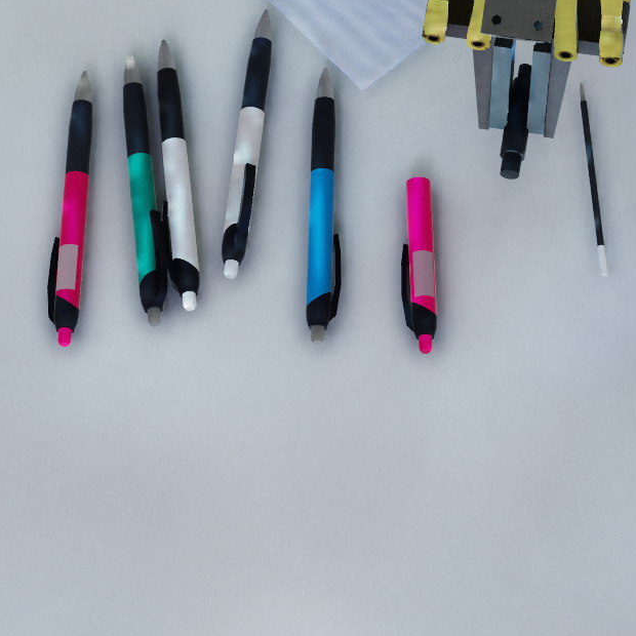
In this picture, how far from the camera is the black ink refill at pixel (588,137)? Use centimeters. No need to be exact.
127 centimetres.

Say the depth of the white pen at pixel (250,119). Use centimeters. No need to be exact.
127 centimetres.

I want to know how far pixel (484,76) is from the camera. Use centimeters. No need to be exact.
119 centimetres.

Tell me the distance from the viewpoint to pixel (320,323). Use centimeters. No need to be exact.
123 centimetres.

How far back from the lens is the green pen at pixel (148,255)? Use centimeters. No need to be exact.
124 centimetres.

